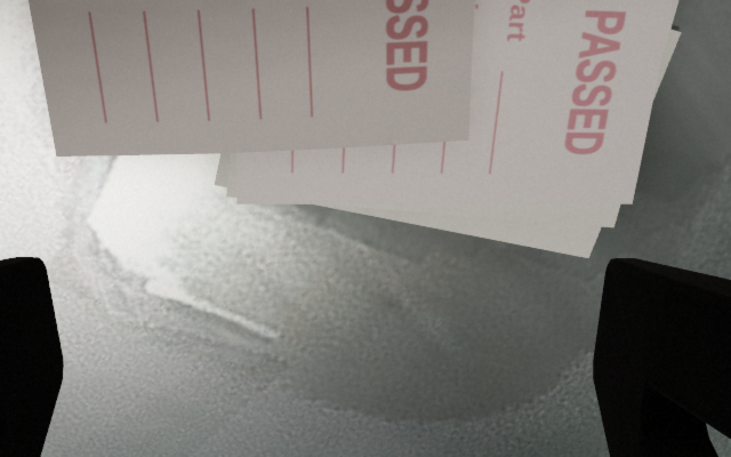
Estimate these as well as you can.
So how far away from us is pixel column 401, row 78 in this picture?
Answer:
About 17.9 cm.
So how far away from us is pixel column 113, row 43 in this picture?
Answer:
About 17.1 cm.
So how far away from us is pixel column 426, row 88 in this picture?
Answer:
About 18.1 cm.
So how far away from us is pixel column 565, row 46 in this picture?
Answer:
About 18.3 cm.
